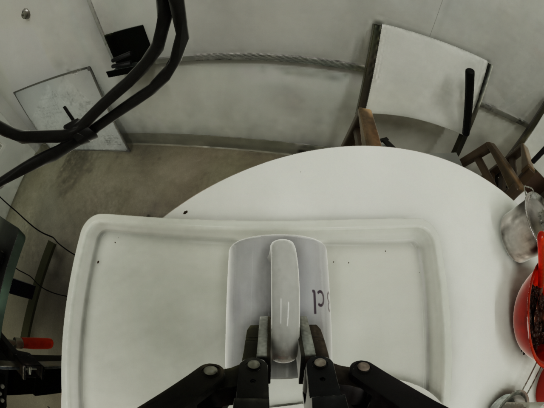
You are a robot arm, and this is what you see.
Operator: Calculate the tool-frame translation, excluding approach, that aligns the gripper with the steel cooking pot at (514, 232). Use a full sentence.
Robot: Move the gripper 13.8 inches to the right and 0.7 inches up.
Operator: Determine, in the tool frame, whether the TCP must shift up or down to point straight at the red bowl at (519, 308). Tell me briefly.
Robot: It's down.
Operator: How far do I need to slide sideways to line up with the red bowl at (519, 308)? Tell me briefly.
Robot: About 12.7 inches to the right.
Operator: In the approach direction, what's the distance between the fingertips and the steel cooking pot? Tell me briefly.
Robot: Approximately 4.2 inches.
